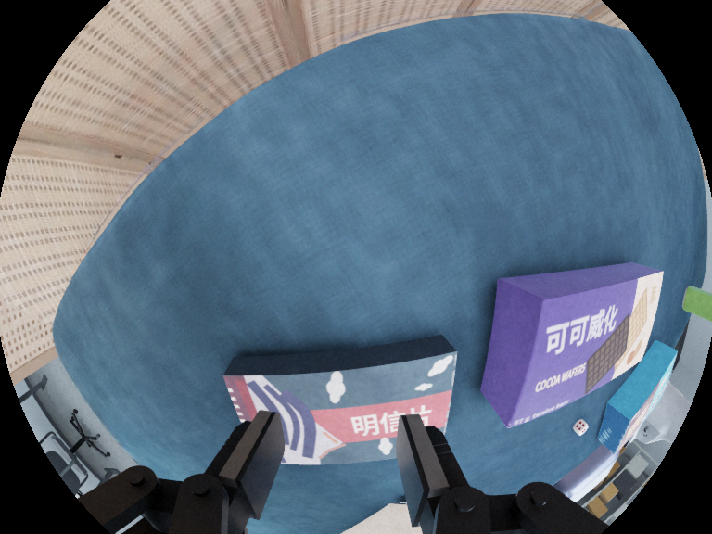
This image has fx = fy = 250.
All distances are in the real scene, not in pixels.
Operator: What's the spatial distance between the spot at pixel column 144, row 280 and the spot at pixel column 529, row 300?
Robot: 10.1 in.
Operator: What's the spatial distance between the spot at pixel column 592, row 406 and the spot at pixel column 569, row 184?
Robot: 12.2 in.
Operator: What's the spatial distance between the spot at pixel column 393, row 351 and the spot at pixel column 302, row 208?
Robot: 3.9 in.
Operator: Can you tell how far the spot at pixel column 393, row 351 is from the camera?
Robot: 5.7 in.
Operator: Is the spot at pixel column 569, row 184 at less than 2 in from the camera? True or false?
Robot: False.
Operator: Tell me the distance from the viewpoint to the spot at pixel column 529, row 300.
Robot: 4.5 in.
